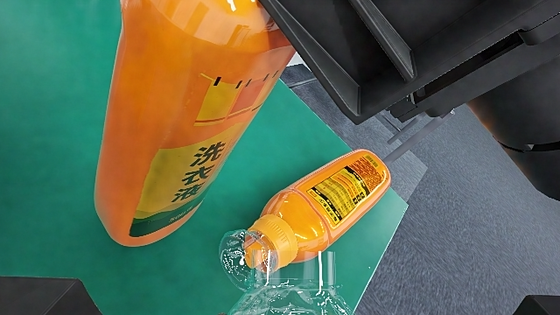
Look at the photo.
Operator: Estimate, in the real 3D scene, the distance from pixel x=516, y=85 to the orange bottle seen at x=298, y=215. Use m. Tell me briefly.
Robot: Roughly 0.234 meters in a straight line.
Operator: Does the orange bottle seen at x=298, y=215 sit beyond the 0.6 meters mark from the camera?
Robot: No.
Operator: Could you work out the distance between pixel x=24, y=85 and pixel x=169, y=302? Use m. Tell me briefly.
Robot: Estimated: 0.283 meters.
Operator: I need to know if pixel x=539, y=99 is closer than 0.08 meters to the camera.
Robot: No.
